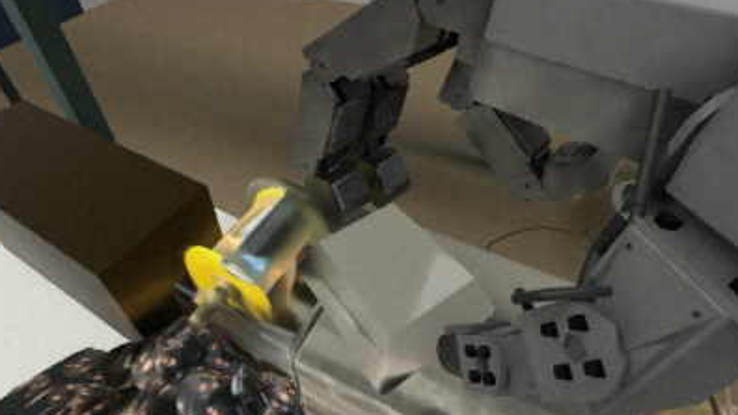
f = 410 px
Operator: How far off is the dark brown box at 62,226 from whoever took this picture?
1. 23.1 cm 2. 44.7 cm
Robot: 1
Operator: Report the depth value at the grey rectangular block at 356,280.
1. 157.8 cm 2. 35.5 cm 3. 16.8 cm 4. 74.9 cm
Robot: 3
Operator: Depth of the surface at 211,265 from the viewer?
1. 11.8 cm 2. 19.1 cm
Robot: 2
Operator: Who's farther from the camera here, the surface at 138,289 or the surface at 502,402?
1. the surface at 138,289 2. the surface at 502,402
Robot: 1
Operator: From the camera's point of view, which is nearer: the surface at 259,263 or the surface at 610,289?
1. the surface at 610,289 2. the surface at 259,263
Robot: 1
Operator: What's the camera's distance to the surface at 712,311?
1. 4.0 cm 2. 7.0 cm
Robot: 2
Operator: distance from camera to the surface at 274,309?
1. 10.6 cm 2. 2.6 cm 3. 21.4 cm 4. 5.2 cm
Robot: 3
